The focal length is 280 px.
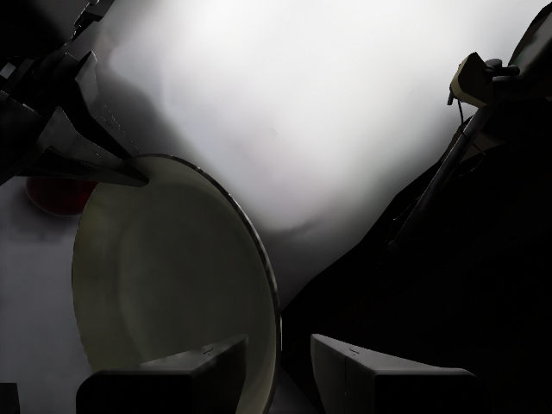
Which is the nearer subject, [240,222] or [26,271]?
[240,222]

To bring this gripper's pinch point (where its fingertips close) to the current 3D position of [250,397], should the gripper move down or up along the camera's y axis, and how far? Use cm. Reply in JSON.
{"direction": "down", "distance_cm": 4.8}

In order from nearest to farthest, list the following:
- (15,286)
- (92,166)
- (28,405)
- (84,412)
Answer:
(84,412), (92,166), (28,405), (15,286)

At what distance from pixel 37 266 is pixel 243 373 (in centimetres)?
28.3

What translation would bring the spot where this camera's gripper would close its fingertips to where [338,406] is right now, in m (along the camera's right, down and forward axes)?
(0.019, 0.001, -0.045)

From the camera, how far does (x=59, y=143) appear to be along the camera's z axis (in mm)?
143

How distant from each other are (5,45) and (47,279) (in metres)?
0.27

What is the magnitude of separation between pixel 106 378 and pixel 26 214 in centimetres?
34.8

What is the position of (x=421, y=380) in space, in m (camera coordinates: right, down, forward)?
(0.036, 0.043, 0.070)

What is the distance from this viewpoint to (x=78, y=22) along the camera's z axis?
186 millimetres

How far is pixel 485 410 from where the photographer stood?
0.232 ft

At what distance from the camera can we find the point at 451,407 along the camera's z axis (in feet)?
0.23

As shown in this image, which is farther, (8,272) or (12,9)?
(8,272)

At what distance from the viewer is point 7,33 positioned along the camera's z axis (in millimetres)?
96

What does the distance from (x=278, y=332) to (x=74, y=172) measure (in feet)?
0.51

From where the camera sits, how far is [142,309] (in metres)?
0.23

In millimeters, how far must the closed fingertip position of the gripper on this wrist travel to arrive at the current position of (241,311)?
46

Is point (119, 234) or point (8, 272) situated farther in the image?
point (8, 272)

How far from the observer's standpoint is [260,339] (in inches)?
6.83

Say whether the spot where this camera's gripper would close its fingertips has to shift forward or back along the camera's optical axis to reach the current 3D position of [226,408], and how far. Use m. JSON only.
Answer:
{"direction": "back", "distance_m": 0.042}

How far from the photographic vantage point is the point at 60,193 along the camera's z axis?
323 millimetres

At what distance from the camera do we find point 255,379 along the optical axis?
6.83 inches

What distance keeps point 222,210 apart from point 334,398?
121mm

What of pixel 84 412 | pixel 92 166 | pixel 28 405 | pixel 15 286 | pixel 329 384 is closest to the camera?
pixel 84 412

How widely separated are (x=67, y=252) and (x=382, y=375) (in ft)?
1.22

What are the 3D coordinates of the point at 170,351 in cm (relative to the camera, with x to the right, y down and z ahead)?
(-8.0, 10.9, 21.5)

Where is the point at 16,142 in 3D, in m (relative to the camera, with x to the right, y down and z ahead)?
(-0.117, -0.029, 0.129)
